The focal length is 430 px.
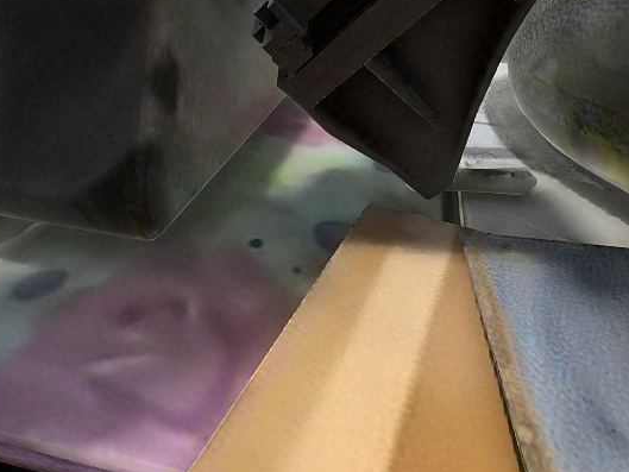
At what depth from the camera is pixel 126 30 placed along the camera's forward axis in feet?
0.391

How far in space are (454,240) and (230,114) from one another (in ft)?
0.342

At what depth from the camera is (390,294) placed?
0.127 meters

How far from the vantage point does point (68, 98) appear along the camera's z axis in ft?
0.409

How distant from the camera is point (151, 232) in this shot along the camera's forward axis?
0.450ft

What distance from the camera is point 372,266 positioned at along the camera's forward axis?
137mm

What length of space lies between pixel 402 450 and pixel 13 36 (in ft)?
0.492

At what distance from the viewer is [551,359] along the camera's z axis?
0.105 meters

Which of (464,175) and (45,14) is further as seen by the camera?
(464,175)

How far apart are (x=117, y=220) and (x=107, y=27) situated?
5.5 centimetres

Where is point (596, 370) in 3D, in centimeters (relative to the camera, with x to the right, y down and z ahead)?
(6.8, 3.2, 10.3)

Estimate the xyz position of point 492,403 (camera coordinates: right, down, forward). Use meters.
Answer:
(0.041, 0.038, 0.099)

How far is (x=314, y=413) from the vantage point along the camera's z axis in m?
0.096

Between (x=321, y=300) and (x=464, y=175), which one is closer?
(x=321, y=300)

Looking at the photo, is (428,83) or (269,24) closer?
(269,24)

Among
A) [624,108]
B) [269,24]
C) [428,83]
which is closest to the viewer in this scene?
[269,24]

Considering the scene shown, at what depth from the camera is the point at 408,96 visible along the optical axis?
0.426ft

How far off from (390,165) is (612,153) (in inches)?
4.34

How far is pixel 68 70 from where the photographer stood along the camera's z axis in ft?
0.405

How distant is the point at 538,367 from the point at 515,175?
0.411 ft

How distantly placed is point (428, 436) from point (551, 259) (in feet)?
0.264

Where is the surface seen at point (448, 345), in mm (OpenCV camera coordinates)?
(35, 28, 113)

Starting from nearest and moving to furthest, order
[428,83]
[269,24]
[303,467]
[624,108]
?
[303,467]
[269,24]
[428,83]
[624,108]
